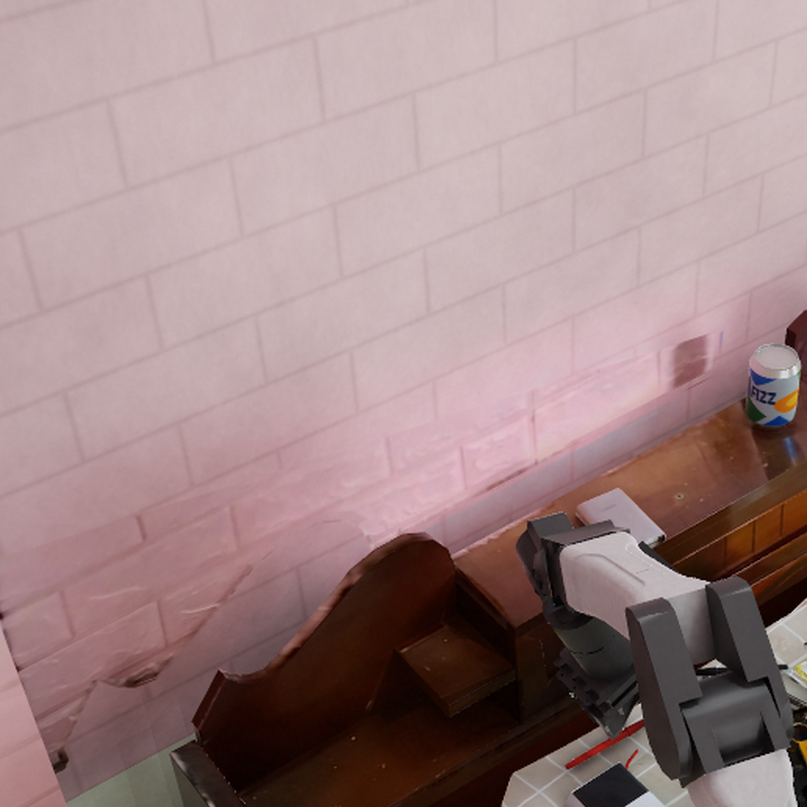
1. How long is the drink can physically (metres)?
That's around 0.10 meters.
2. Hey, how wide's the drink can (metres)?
About 0.06 meters across.
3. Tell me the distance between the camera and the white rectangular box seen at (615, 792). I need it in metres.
About 1.37 meters.
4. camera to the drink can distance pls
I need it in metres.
I'd say 1.78 meters.
